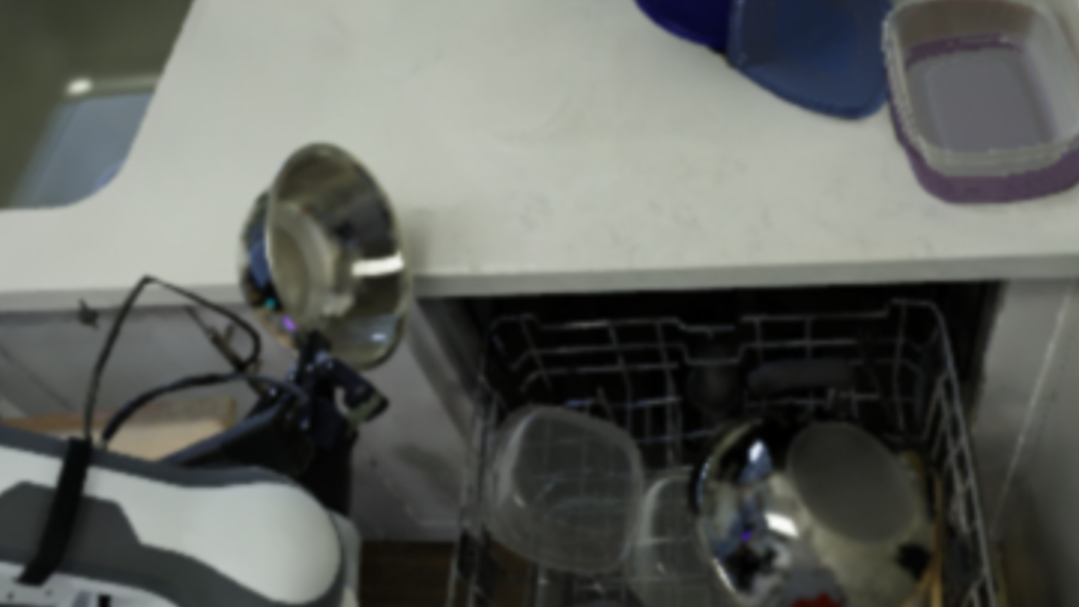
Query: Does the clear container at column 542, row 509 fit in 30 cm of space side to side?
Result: Yes
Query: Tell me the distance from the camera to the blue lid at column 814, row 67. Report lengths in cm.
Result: 107.8 cm
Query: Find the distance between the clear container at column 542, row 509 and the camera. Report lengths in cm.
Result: 110.2 cm
